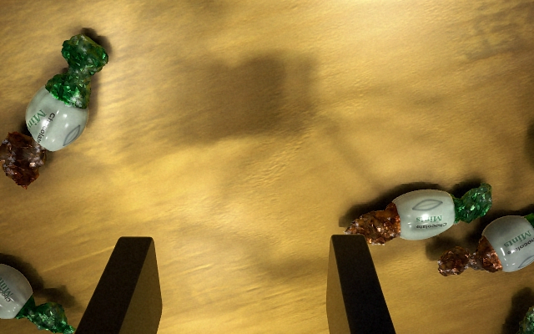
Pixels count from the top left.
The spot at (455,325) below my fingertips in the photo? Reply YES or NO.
YES

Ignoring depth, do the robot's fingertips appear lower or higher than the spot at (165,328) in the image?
higher

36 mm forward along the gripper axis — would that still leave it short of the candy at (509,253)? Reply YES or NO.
YES

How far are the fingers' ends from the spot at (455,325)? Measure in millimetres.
166 mm

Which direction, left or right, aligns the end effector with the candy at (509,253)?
right

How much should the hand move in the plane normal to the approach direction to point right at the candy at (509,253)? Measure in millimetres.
right by 104 mm / down by 49 mm

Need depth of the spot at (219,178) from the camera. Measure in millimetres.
198 mm

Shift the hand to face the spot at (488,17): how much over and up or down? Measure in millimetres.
right by 83 mm / up by 41 mm

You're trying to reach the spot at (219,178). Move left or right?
left

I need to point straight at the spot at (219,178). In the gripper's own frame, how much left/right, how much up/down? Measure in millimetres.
left by 14 mm / down by 22 mm

